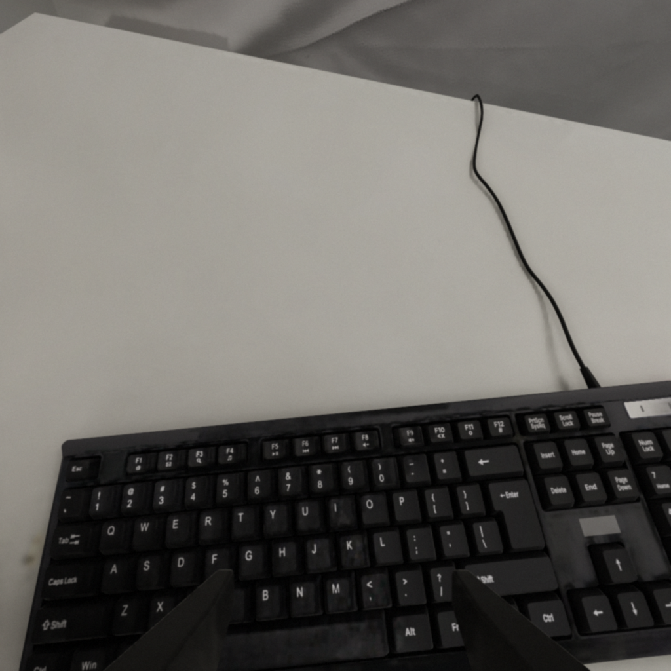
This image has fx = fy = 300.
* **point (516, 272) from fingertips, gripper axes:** Right 15.9 cm / up 12.3 cm / forward 18.6 cm.
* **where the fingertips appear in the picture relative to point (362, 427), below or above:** Below.
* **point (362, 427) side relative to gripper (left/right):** Right.
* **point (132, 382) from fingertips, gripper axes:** Left 16.3 cm / up 3.1 cm / forward 15.6 cm.
